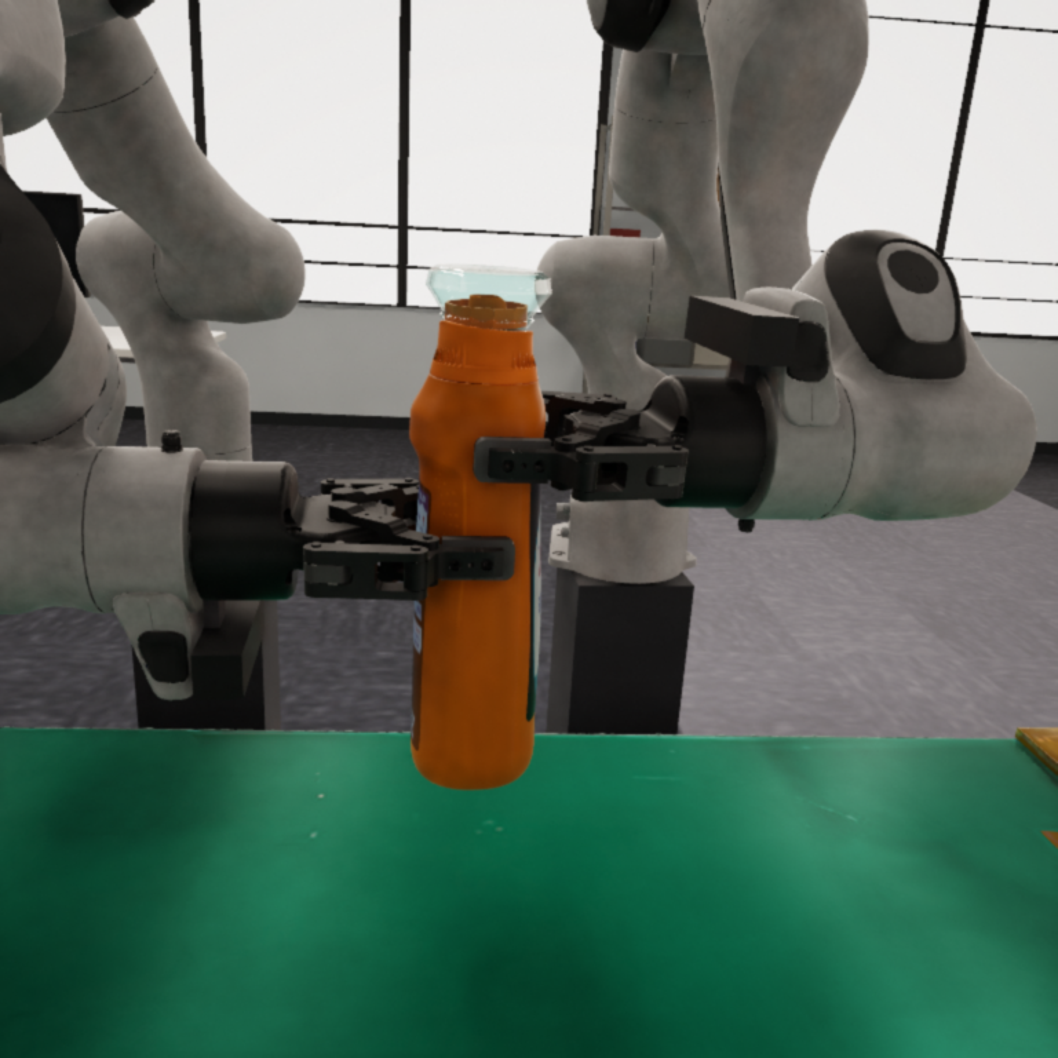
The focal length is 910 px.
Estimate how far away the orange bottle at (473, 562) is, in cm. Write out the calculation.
Real size ≈ 25.7 cm
Opposite edges: (468, 790), (479, 328)
Apparent size = √((479 − 468)² + (790 − 328)²) = 462 px
Depth = focal length × real size ÷ apparent size = 910 × 25.7 ÷ 462 = 50.6 cm
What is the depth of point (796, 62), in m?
0.610
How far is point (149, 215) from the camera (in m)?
0.857
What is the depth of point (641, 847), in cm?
64.8
